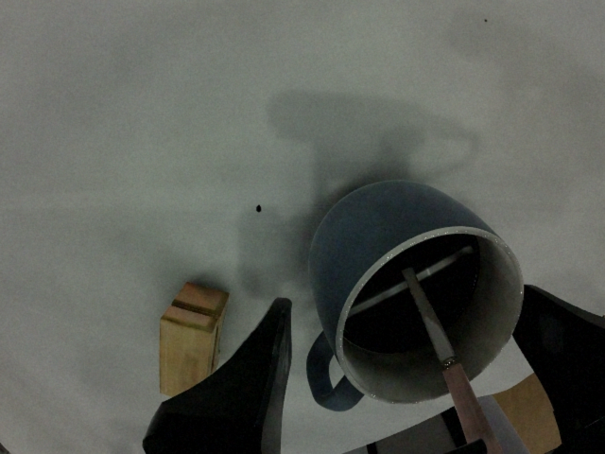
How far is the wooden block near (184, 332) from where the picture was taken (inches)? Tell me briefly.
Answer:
That's 5.9 inches.
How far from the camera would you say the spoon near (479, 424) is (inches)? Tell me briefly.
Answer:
The spoon near (479, 424) sits about 3.6 inches away.
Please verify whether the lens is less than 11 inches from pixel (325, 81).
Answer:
yep
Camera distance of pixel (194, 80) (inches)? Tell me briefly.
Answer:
It's roughly 6.2 inches from the lens.
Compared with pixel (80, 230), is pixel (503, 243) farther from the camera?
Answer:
nope
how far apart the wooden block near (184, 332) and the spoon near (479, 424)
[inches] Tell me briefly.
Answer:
Around 5.7 inches.
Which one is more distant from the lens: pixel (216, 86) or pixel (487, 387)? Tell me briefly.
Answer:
pixel (487, 387)
